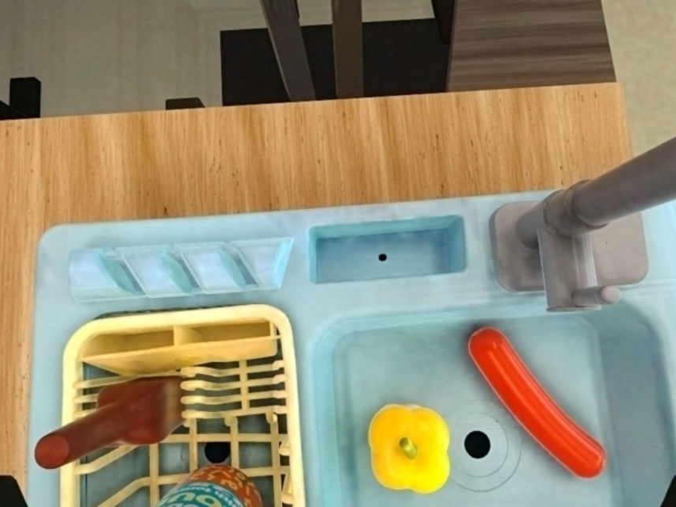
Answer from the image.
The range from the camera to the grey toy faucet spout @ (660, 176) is 14.8 cm.
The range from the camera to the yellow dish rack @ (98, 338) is 27.7 cm.
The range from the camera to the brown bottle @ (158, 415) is 25.1 cm.
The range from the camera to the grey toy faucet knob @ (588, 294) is 19.4 cm.
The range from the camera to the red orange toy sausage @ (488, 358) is 28.9 cm.
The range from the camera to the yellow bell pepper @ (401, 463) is 25.2 cm.
